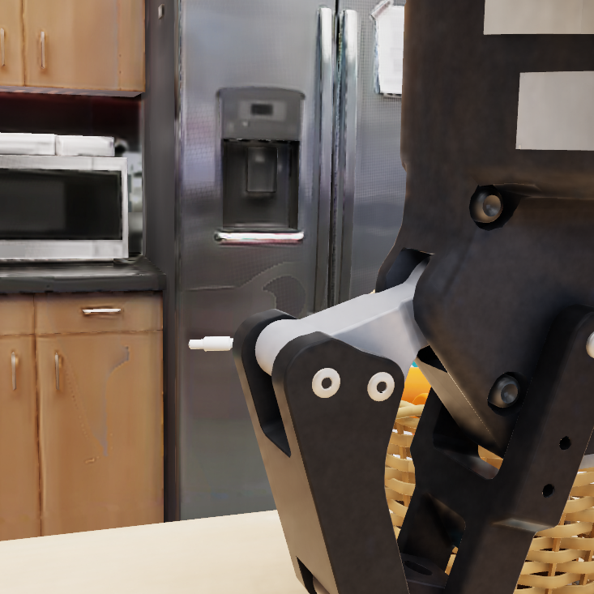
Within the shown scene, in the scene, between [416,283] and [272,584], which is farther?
[272,584]

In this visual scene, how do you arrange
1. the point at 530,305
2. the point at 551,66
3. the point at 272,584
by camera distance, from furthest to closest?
the point at 272,584, the point at 530,305, the point at 551,66

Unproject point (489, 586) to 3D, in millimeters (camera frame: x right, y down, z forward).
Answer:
(35, 53, 162)

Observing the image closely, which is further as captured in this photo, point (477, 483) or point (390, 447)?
point (390, 447)

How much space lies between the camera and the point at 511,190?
0.151 meters

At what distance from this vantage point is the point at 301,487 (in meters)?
0.149

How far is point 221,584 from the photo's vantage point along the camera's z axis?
0.416 meters

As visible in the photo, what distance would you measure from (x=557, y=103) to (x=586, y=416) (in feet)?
0.182

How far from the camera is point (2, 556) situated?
443mm

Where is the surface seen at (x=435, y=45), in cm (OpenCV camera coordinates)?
(2.3, -4.2, 15.3)

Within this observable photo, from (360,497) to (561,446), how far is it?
38 mm

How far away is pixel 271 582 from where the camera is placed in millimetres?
419

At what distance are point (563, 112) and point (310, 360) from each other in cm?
5.4

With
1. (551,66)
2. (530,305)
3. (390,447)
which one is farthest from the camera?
(390,447)

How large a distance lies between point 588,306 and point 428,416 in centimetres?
4.2

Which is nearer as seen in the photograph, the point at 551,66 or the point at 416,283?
the point at 551,66

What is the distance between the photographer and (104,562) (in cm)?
43.7

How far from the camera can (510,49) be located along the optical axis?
0.140 meters

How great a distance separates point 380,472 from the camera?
0.488 feet

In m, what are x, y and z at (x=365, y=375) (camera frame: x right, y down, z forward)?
(0.011, 0.013, 0.145)

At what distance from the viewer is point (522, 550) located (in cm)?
16.3
